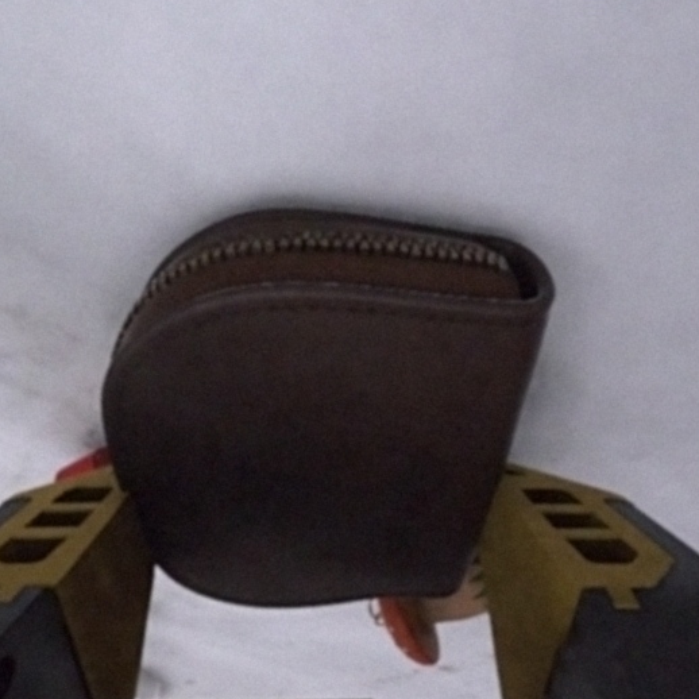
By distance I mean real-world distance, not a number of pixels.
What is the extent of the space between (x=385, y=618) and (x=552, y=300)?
148 millimetres

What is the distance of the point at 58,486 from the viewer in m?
0.126

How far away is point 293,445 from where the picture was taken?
0.114 metres

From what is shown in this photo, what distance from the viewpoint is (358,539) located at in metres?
0.137

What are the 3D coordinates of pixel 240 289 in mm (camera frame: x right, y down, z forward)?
(-18, -10, 92)

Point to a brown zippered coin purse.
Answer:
(390, 398)

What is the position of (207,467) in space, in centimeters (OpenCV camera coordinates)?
(-3.0, 2.5, 11.9)

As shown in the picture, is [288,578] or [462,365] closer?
[462,365]

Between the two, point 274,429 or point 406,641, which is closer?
point 274,429

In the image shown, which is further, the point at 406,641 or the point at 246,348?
the point at 406,641

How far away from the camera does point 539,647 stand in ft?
0.348

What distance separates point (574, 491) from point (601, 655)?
0.046 metres

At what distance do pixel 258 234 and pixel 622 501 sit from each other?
3.68 inches

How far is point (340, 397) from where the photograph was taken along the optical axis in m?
0.106

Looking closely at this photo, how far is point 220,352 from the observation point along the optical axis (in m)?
0.098

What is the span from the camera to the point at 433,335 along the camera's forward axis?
0.329 ft

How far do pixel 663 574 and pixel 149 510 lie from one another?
3.95 inches

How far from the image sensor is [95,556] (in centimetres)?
10.3
